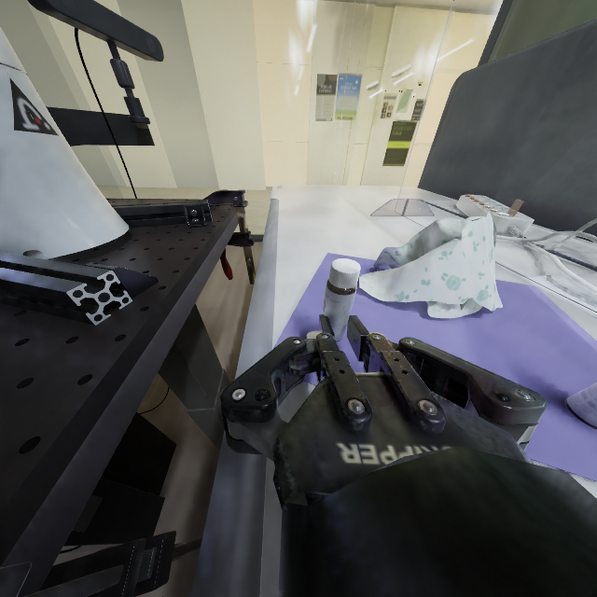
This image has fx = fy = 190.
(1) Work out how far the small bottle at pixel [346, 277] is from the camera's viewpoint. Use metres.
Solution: approx. 0.131 m
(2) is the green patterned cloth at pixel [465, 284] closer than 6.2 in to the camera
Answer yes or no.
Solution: no
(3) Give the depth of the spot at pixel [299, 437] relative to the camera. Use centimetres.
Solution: approx. 6.4 cm
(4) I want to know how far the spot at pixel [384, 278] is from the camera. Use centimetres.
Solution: approx. 25.3 cm
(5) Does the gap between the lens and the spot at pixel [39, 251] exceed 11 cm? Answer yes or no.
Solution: yes
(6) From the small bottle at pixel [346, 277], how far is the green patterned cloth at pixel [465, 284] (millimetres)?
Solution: approx. 171 mm
